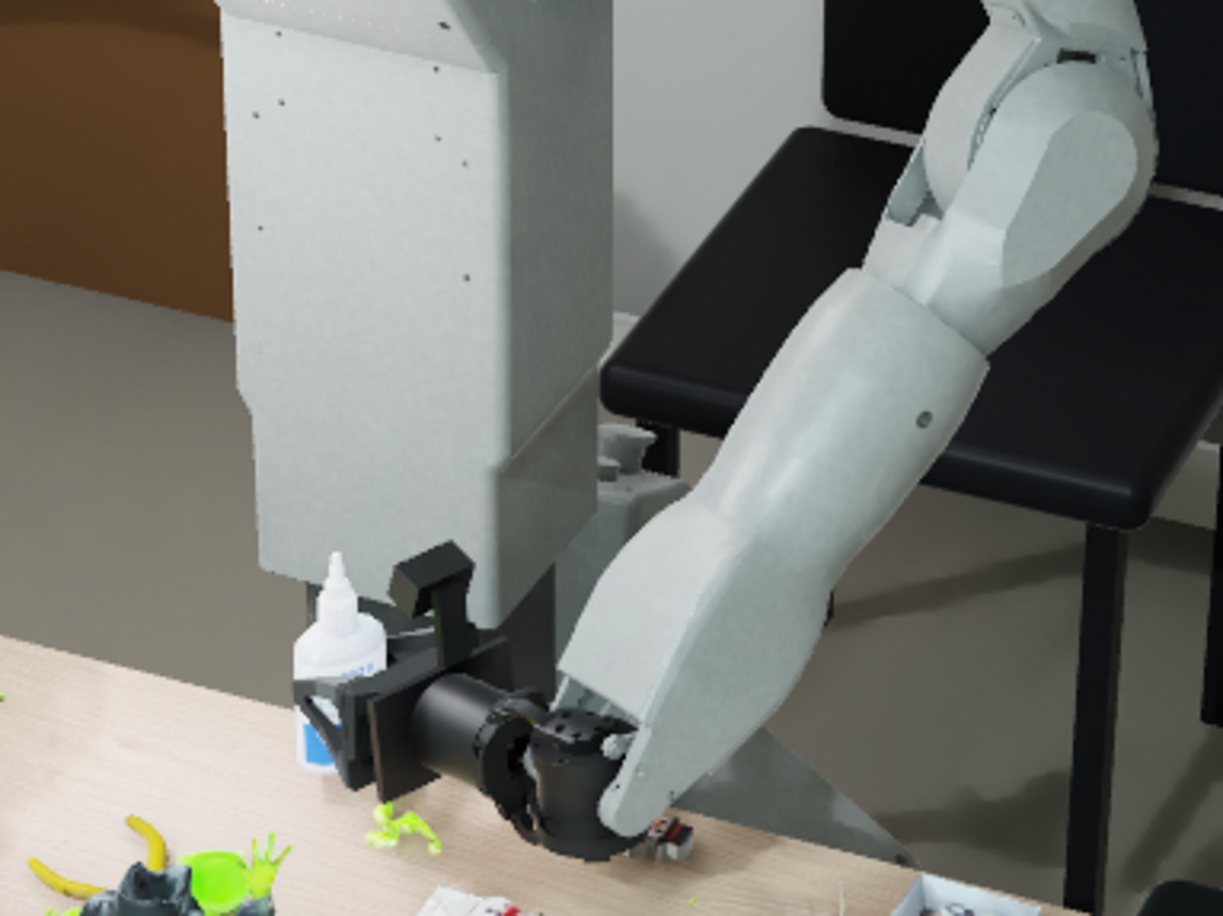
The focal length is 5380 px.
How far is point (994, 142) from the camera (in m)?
2.936
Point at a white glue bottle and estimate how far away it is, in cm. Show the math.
Position in the image: (343, 630)
Edges: (303, 635), (383, 635)
Size in pixels = 383 - 303 = 80 px
Physical size: about 4.7 cm
Distance = focal length * physical size / size in pixels = 5380 * 4.7 / 80 = 316.1 cm
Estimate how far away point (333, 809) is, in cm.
314.2
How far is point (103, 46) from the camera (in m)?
4.900
